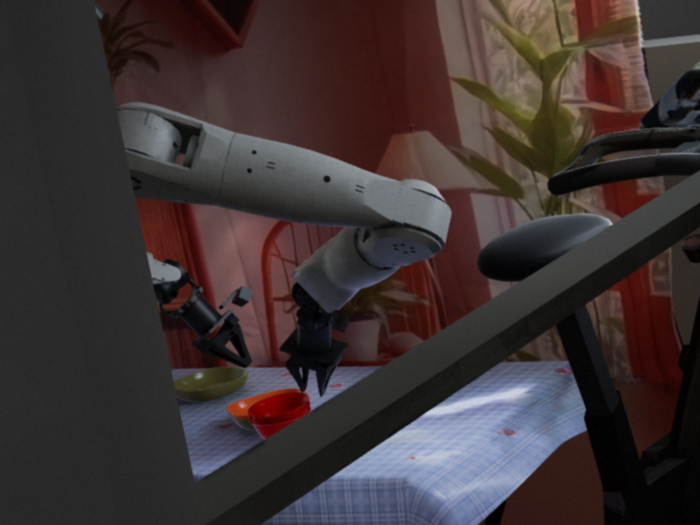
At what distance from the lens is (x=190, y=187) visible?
3105 mm

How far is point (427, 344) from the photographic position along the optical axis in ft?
7.152

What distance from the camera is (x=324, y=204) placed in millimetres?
3102

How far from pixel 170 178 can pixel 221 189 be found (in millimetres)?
75

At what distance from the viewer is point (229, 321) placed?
3.904 metres

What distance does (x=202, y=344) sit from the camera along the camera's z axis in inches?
155.17

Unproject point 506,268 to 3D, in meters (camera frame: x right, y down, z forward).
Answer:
(0.230, 0.009, 3.089)

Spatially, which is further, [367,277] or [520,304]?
[367,277]

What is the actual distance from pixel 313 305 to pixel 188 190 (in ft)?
1.660

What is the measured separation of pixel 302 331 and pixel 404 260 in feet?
1.421

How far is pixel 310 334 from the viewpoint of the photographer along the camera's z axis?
359.7 cm

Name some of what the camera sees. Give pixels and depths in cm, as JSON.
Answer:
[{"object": "green square dish", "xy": [236, 379], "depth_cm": 409.2}, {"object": "red bowl", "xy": [284, 410], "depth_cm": 376.8}]

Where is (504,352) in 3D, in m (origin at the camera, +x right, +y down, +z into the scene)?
(0.160, 0.093, 2.181)

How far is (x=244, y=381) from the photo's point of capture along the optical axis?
411.7 cm

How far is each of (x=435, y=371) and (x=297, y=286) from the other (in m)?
1.497

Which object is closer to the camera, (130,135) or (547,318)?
(547,318)

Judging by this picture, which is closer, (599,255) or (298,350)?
(599,255)

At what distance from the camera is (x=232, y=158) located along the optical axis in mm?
3098
